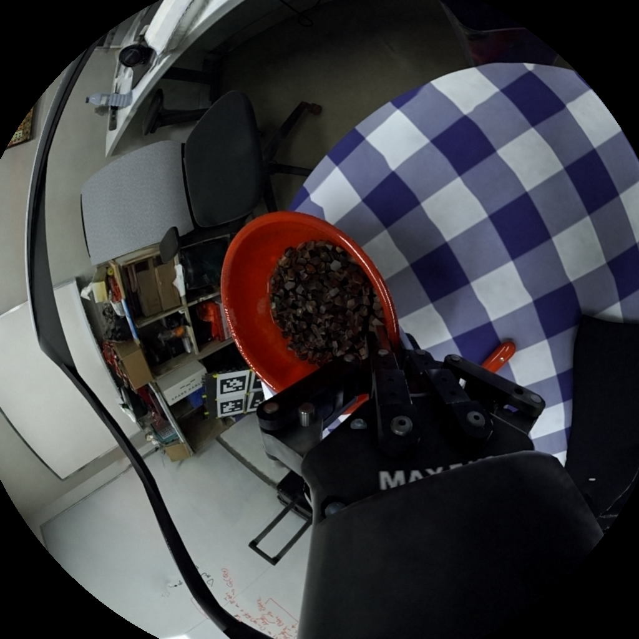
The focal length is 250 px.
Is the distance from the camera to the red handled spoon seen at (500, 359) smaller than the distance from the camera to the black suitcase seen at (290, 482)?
Yes.
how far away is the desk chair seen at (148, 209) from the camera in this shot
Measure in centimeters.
78.3 cm.
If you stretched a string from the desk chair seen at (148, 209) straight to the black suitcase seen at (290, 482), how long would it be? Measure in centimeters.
149.7 cm.
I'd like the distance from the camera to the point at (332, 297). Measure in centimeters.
19.2 cm.
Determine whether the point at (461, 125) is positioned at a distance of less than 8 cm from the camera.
No.
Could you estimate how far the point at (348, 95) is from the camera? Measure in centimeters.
73.8 cm.
